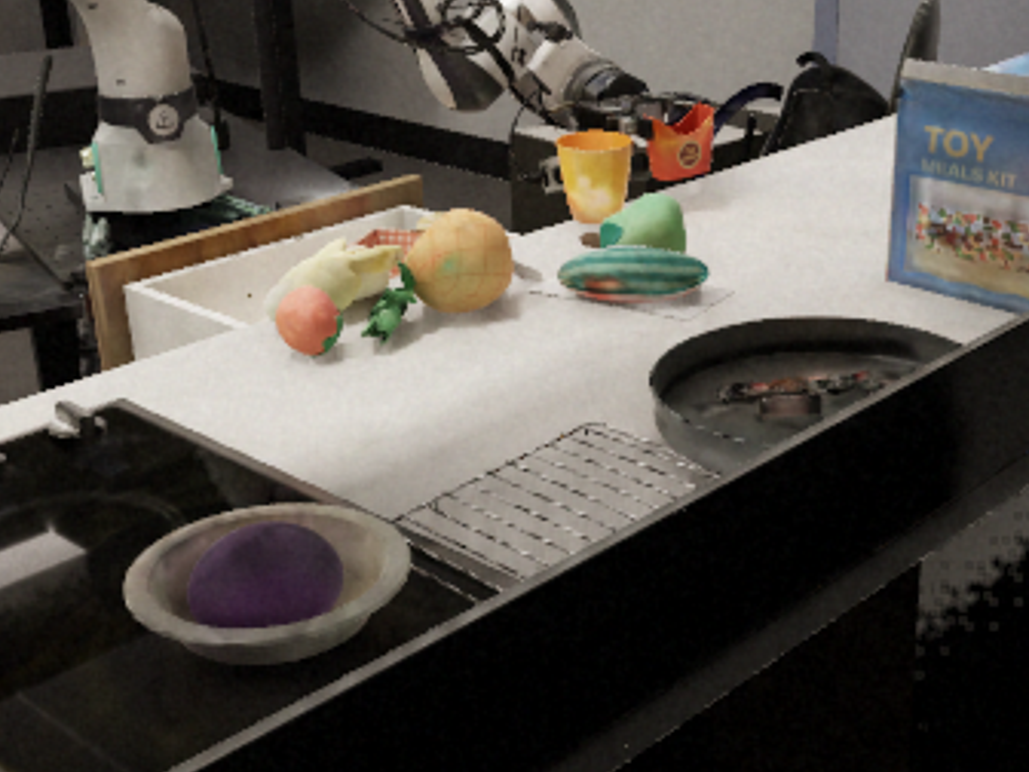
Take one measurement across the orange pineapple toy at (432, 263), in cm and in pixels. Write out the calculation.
Real span ≈ 7.2 cm
Edges: (420, 236), (455, 312)
Span in the image = √((455 - 420)² + (312 - 236)²) = 84 px
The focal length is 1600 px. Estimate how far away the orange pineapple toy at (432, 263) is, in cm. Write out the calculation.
Depth = focal length · real span / span in the image = 1600 · 7.2 / 84 = 137.1 cm
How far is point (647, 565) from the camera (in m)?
0.82
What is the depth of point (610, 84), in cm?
176.3
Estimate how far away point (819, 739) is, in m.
1.17
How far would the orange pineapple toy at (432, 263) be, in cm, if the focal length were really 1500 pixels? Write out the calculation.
Depth = focal length · real span / span in the image = 1500 · 7.2 / 84 = 128.6 cm
